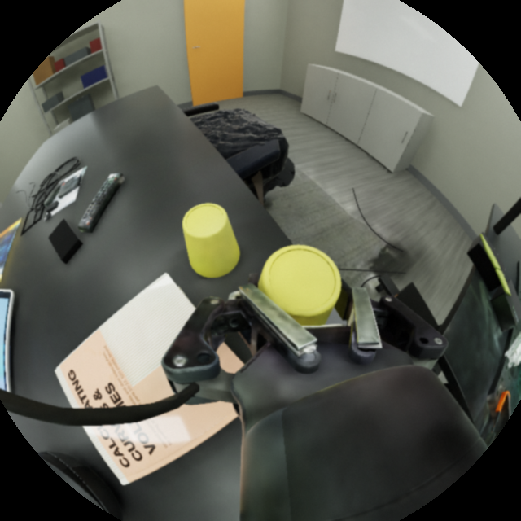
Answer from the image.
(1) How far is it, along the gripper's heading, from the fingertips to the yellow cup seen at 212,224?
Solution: 3 inches
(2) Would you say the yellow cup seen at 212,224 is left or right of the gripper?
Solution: left
